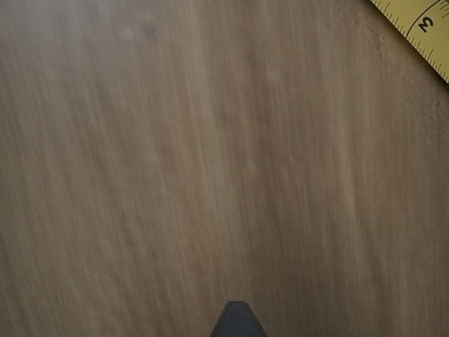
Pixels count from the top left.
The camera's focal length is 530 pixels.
[request] Determine which is closer to the fingertips between the spot at [388, 310] and the spot at [261, 10]. Return JSON.
[reply] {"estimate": "spot at [261, 10]"}
[request] Which direction, left or right, aligns the end effector with the spot at [386, 204]? Return JSON.
[reply] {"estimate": "right"}
[request] How far should I advance the hand so its fingertips are level with the spot at [386, 204] (inches)? Return JSON.
[reply] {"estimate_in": 4.1}
